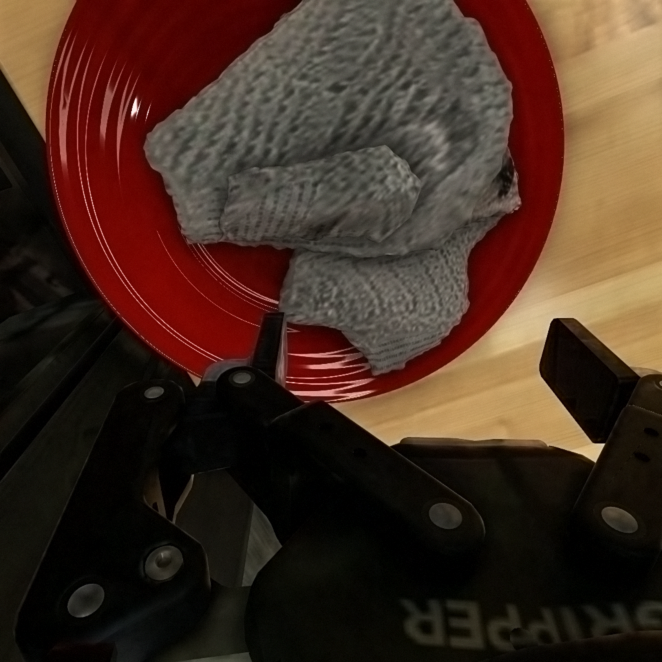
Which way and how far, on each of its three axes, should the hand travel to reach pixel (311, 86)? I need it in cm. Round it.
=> left by 4 cm, up by 7 cm, forward by 8 cm
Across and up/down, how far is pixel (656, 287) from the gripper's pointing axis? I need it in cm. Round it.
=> right by 18 cm, down by 4 cm
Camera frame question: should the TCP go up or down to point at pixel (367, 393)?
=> down
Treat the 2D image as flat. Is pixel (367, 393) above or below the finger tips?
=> below
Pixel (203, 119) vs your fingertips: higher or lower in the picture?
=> higher
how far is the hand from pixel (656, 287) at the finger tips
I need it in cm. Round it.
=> roughly 22 cm
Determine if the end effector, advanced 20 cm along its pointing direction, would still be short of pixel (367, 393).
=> no
